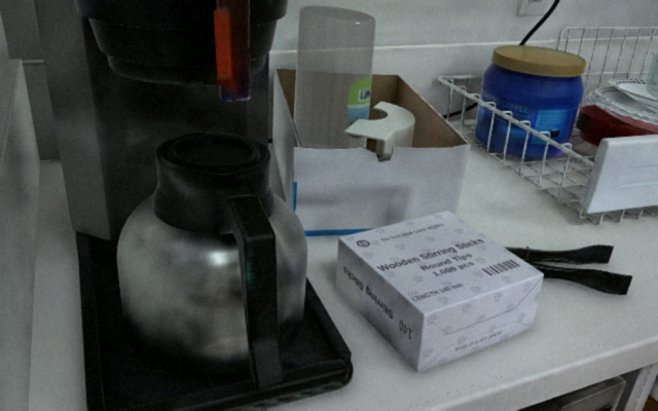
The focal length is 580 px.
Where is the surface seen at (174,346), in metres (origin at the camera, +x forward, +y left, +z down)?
(0.466, 0.124, 0.113)

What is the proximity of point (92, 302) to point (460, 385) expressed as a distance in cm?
34.3

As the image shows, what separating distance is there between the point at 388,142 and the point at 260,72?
0.24 metres

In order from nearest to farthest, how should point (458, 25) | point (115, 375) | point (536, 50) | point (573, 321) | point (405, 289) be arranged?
1. point (115, 375)
2. point (405, 289)
3. point (573, 321)
4. point (536, 50)
5. point (458, 25)

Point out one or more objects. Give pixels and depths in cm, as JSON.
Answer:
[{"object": "white printed packet", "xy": [459, 296], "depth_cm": 51.5}, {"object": "steel coffee carafe", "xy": [246, 281], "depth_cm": 39.9}, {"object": "white dish rack", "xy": [626, 164], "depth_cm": 73.4}]

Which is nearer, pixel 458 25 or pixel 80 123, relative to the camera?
pixel 80 123

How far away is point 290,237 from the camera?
0.48 m

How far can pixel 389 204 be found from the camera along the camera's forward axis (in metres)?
0.72

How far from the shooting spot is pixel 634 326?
60.0 cm

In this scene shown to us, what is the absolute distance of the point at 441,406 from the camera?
0.49m

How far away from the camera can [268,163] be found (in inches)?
18.56

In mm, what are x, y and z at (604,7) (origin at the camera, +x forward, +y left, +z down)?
(1198, -565, -407)

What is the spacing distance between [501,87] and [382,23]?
0.23m

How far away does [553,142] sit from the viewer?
2.621ft

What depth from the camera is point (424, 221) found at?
0.64 metres

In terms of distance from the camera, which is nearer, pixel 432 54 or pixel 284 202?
pixel 284 202

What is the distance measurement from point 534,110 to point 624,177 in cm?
22.6

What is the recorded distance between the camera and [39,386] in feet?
1.58
